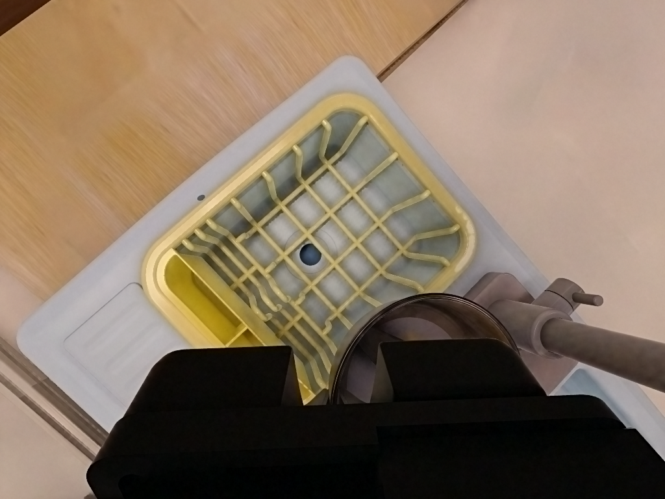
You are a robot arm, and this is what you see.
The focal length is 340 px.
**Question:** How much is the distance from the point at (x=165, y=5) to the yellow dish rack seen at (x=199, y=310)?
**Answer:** I'd say 27.0 cm.

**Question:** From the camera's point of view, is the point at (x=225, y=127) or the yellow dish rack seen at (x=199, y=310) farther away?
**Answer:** The point at (x=225, y=127) is deeper.

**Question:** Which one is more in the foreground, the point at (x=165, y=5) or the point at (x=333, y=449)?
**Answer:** I'd say the point at (x=333, y=449).

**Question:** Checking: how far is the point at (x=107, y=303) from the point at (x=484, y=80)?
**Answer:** Somewhere around 39.1 cm.

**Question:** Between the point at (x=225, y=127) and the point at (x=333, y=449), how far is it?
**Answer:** Approximately 31.1 cm.

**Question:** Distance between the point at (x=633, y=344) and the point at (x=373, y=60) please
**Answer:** They're about 29.8 cm apart.

